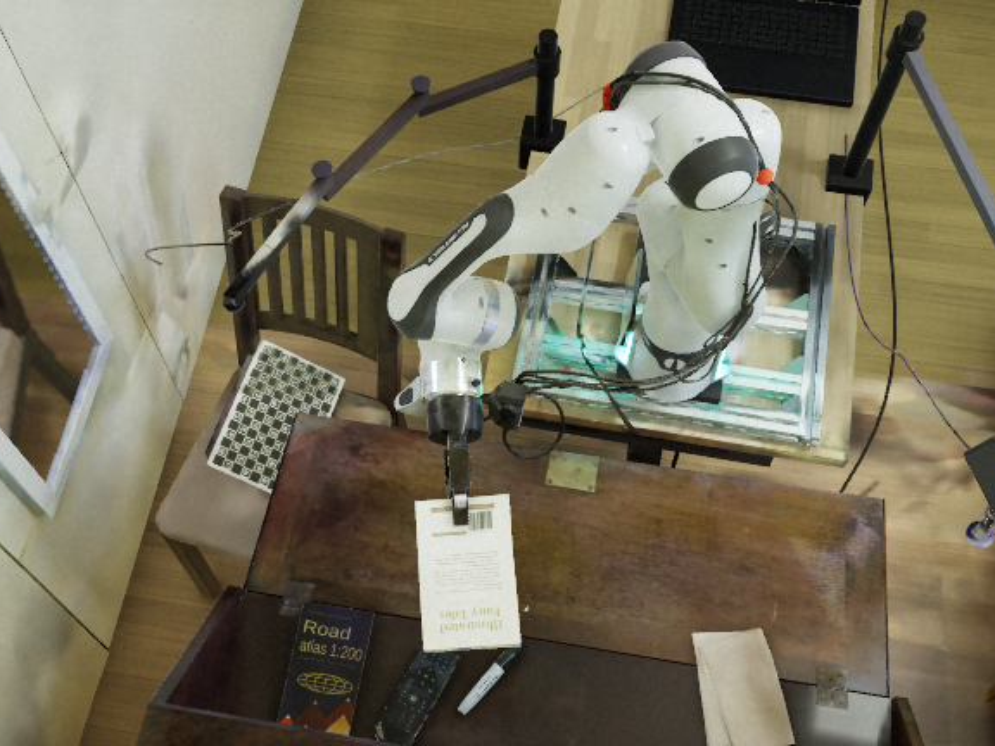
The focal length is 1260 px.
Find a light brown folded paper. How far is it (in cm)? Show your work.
Pixel: (750, 703)
Endpoints: (701, 695), (778, 684)
Apparent size = √((778 − 701)² + (695 − 684)²) = 78 px
Real size ≈ 11.2 cm
Depth = focal length × real size / apparent size = 1260 × 11.2 / 78 = 180.9 cm
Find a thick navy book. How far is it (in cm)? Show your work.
Pixel: (313, 674)
Endpoints: (290, 660), (360, 675)
Apparent size = √((360 − 290)² + (675 − 660)²) = 72 px
Real size ≈ 10.6 cm
Depth = focal length × real size / apparent size = 1260 × 10.6 / 72 = 185.5 cm
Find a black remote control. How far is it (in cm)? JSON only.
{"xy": [415, 696], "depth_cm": 180.9}
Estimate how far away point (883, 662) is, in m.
1.84
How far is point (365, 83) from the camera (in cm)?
339.0
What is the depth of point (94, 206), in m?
2.28
